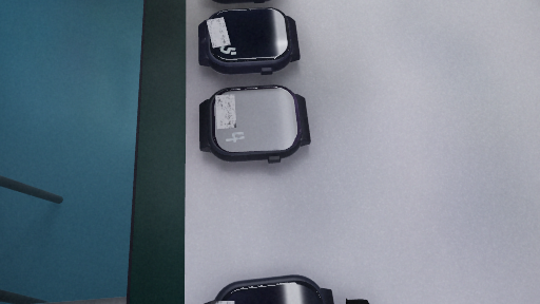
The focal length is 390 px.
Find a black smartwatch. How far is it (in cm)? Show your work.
Location: (282, 133)
Edge pixels: (199, 124), (309, 124)
Size in the image = 309 - 199 = 110 px
Actual size ~ 5.6 cm
Distance = focal length * actual size / size in the image = 390 * 5.6 / 110 = 19.9 cm
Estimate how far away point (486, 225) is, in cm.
19.4
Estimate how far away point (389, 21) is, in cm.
24.3
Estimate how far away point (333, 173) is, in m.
0.20
